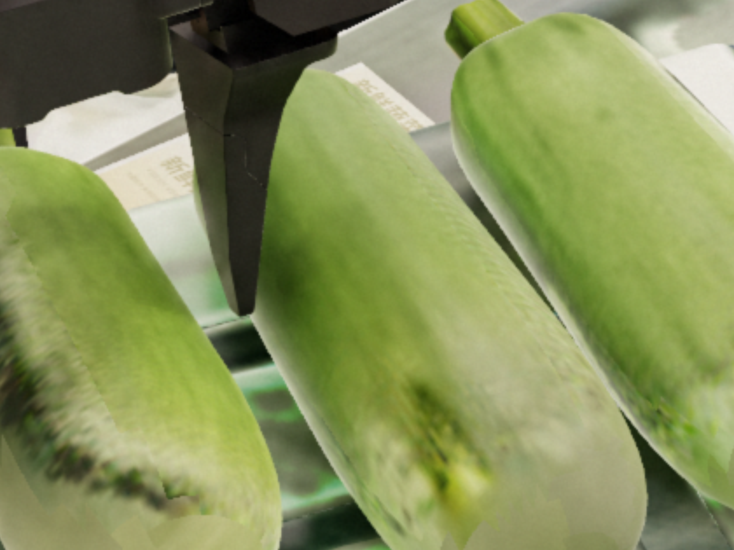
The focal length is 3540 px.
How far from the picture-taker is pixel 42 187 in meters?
0.91

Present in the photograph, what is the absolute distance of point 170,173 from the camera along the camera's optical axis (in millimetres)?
1190

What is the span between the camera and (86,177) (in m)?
0.93

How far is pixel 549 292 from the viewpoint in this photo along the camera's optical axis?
3.023 ft

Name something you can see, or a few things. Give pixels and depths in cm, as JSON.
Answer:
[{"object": "courgette", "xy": [685, 323], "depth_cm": 86.4}, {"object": "green gourd", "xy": [152, 454], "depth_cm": 82.4}]

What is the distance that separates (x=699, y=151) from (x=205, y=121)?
0.13 meters

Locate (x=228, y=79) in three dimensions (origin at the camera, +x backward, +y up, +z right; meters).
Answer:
(-0.858, 0.047, -0.034)

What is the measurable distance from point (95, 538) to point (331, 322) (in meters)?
0.10

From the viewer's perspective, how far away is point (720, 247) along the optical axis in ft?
2.87

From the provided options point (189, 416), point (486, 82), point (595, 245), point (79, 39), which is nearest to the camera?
point (79, 39)

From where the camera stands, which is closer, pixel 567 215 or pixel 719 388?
pixel 719 388

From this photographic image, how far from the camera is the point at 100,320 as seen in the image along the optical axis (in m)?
0.86

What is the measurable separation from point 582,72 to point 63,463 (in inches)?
7.76

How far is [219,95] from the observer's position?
86.8 centimetres

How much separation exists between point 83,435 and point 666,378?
0.14m

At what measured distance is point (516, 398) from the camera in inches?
33.04

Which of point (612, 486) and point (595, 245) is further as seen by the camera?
point (595, 245)

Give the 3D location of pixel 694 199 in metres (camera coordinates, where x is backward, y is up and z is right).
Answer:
(-0.889, 0.019, 0.082)
